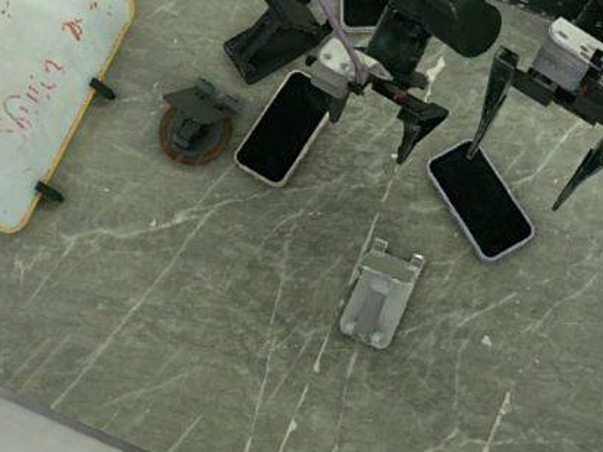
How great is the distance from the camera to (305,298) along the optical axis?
3.945ft

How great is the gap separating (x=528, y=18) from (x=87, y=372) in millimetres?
726

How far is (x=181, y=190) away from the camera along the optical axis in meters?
1.252

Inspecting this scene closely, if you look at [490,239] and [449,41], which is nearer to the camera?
[449,41]

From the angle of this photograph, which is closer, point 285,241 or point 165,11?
point 285,241

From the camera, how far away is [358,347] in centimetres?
118.2

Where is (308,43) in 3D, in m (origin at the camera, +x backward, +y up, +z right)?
(-1.283, 0.242, 0.010)

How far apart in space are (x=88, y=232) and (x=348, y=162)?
1.118 ft

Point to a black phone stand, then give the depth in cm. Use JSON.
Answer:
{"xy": [289, 24], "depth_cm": 119.6}

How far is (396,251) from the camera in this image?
3.964 ft

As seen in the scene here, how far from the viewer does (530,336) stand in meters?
1.167

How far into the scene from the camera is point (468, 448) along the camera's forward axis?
1.140 m

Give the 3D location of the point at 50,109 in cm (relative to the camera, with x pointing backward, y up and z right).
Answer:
(-123.5, 14.7, -31.4)

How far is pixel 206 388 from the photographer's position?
1.185 m

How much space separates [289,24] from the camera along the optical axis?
3.924 ft

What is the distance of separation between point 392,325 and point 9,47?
22.48 inches

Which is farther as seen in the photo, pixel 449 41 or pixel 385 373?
pixel 385 373

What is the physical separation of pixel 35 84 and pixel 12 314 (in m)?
0.286
